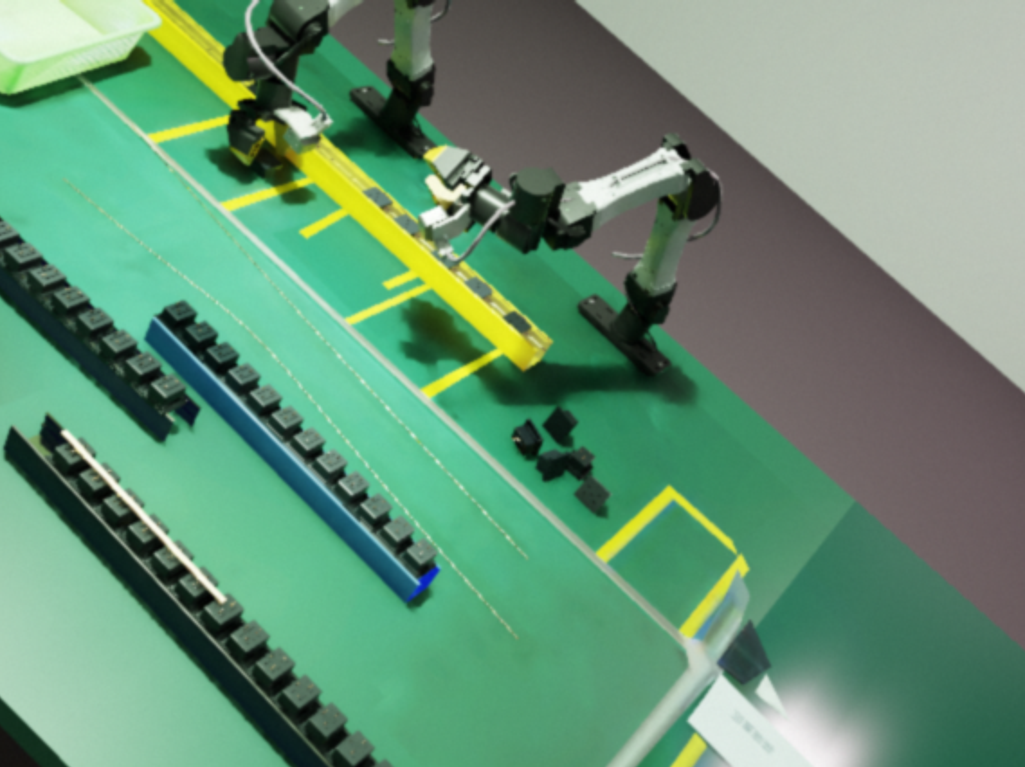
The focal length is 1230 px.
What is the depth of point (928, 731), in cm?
196.0
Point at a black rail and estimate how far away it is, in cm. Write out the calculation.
Pixel: (146, 393)
Edge pixels: (55, 340), (89, 303)
Apparent size = √((89 − 55)² + (340 − 303)²) = 50 px
Real size ≈ 6.6 cm
Distance from the camera = focal length × real size / apparent size = 1230 × 6.6 / 50 = 162.4 cm
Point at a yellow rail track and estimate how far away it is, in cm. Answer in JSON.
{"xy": [528, 348], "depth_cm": 204.6}
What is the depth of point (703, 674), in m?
1.79
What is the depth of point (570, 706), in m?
1.62
